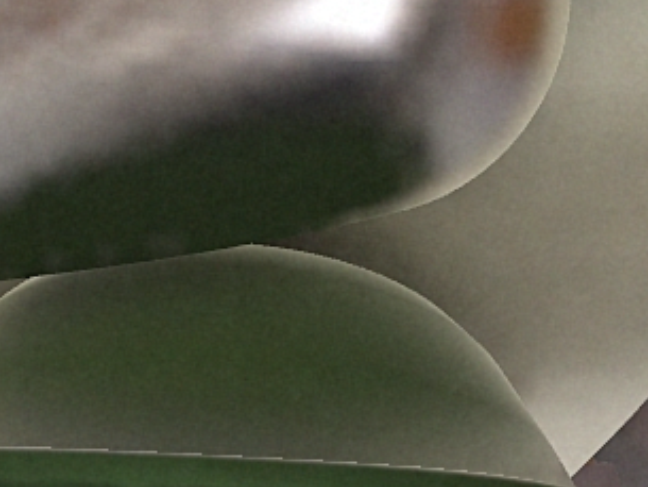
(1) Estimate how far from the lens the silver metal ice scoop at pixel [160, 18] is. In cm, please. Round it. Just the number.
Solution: 6
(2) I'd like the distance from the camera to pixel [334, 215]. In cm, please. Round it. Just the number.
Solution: 9
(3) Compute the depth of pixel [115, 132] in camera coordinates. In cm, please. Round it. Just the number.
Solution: 7
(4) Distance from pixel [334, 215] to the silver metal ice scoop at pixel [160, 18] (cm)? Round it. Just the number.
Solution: 4
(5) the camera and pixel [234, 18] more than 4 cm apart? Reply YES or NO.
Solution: YES
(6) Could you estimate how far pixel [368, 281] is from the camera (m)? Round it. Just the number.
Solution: 0.11
